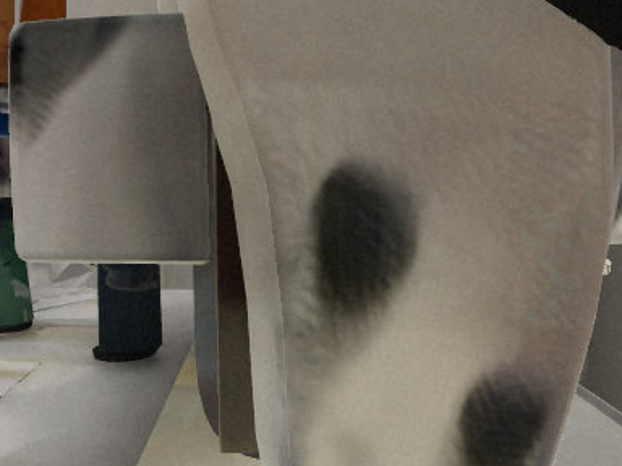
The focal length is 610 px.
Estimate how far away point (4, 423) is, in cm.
30.0
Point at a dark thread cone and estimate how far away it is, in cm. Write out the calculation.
Pixel: (122, 340)
Edge pixels: (99, 313), (161, 313)
Size in the image = 161 - 99 = 62 px
Physical size ~ 4.5 cm
Depth = focal length * physical size / size in the image = 610 * 4.5 / 62 = 44.3 cm
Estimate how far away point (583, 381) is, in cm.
168.2
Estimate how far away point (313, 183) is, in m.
0.074
